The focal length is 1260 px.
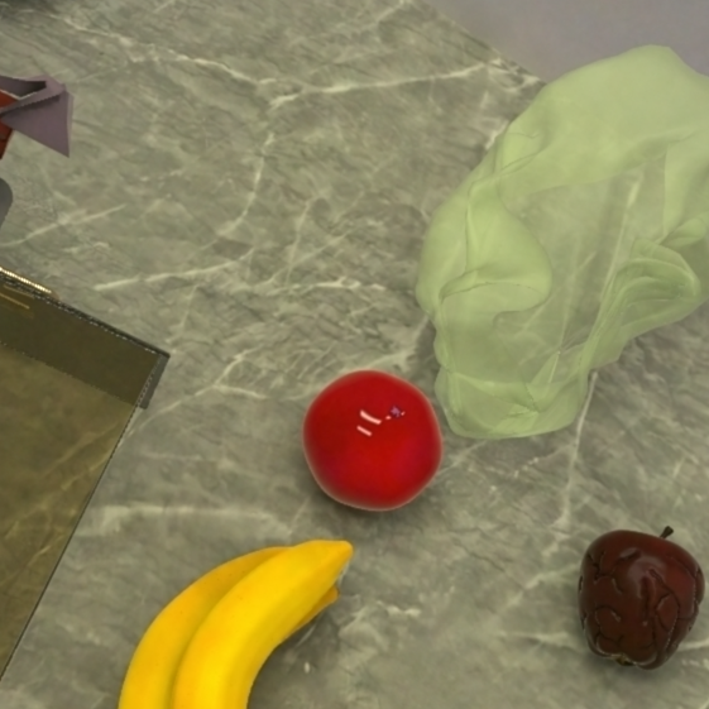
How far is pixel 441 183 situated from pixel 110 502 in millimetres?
307

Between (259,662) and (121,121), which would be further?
(121,121)

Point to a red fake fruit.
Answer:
(381,460)

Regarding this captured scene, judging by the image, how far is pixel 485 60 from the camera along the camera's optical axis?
869mm

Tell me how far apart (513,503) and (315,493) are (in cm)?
11.7

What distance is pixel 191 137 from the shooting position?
75.5 cm

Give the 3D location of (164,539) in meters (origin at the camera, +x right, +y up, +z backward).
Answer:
(-0.095, -0.093, -0.631)

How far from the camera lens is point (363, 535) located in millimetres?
669

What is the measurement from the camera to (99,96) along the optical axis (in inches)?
29.39

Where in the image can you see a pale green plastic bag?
(643, 242)

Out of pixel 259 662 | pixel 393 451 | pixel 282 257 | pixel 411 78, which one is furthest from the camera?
pixel 411 78

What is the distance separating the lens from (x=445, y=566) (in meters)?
0.677

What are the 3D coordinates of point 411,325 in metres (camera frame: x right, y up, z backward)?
(0.033, 0.017, -0.744)

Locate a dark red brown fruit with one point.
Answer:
[650, 581]

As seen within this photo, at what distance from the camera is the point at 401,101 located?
2.707 ft

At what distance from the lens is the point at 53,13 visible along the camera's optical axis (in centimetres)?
76.4

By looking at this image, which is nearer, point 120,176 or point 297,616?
point 297,616

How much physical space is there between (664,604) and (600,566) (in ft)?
0.120

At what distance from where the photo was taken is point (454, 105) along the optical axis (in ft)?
2.753

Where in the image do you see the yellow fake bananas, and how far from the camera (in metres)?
(269, 595), 0.554 metres

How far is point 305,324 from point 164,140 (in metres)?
0.141
